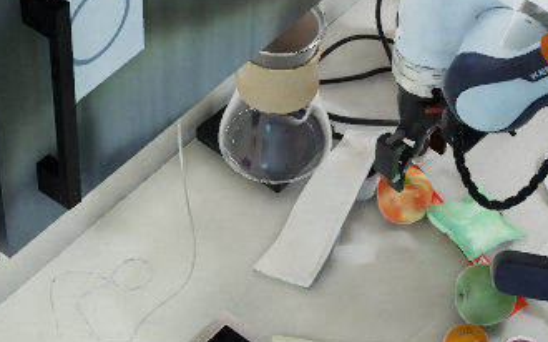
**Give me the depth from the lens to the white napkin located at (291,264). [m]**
2.41 meters.

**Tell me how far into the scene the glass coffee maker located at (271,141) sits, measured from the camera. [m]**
2.42 meters.

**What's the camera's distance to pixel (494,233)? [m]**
2.43 meters.

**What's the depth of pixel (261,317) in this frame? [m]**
2.37 meters.

